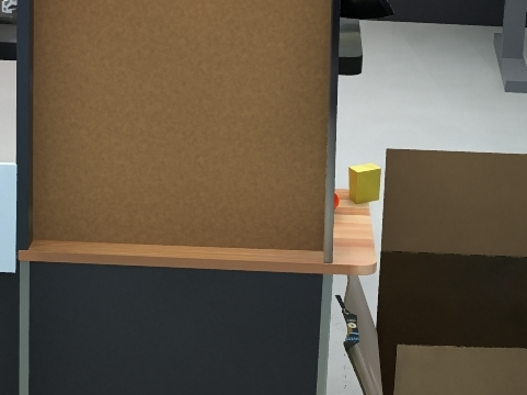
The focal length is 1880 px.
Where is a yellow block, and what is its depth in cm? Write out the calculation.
Location: (368, 176)
Opposite edges: (364, 164), (364, 202)
Span in pixels = 202 - 164 = 38 px
True span ≈ 4.6 cm
Depth = focal length · true span / span in pixels = 1880 · 4.6 / 38 = 227.6 cm
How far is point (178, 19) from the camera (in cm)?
202.8
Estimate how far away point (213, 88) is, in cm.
204.8
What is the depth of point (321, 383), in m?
2.11
